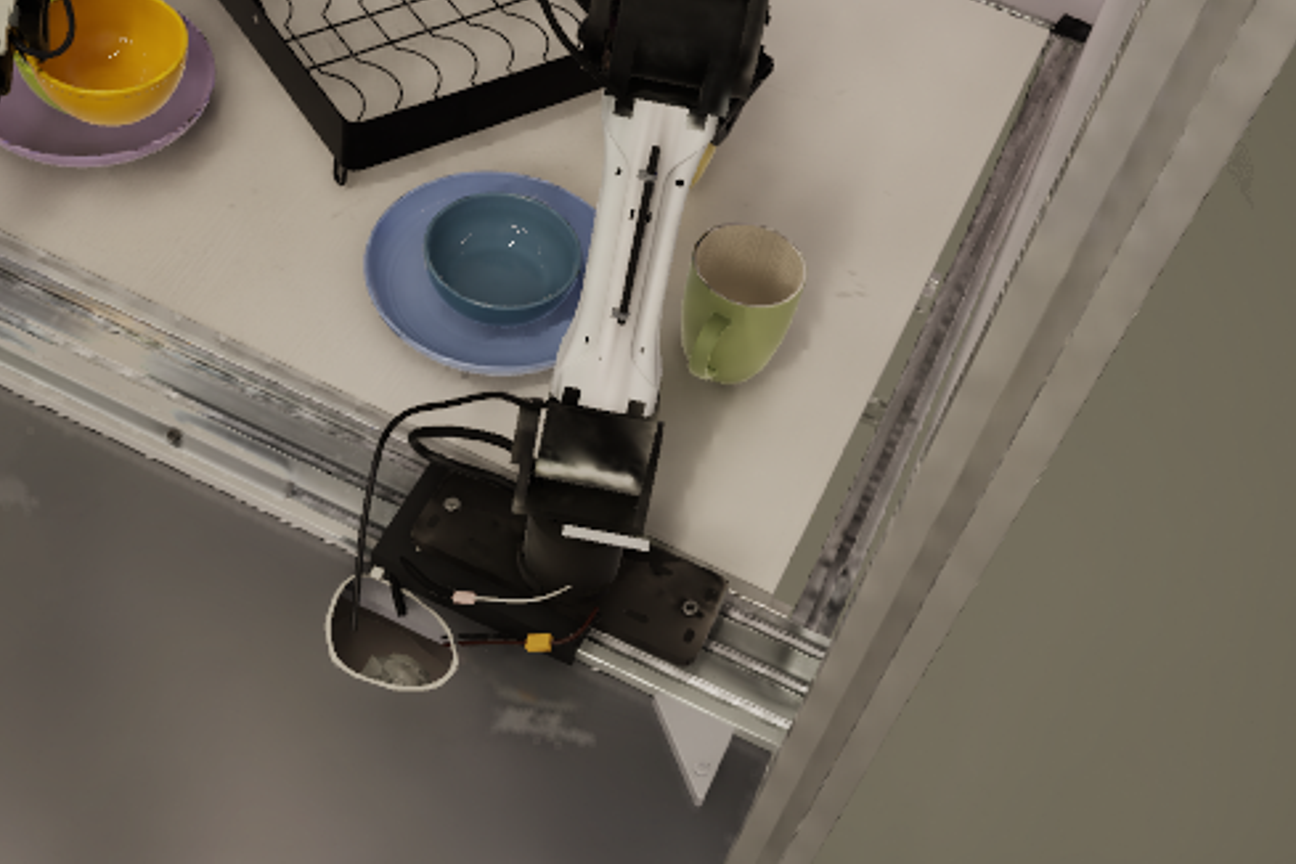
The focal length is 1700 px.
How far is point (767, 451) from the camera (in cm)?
122.7
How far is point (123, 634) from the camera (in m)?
1.07
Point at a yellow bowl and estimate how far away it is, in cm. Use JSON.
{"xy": [115, 67], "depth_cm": 125.1}
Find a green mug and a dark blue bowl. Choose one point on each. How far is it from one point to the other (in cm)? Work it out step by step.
Green mug: at (759, 300), depth ≈ 127.2 cm
Dark blue bowl: at (526, 274), depth ≈ 128.9 cm
Gap in the image plane ≈ 17.7 cm
Depth gap = 128.9 - 127.2 = 1.7 cm
Distance = √(gap in the image plane² + depth gap²) = √(17.7² + 1.7²) = 17.8 cm
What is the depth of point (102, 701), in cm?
104.1
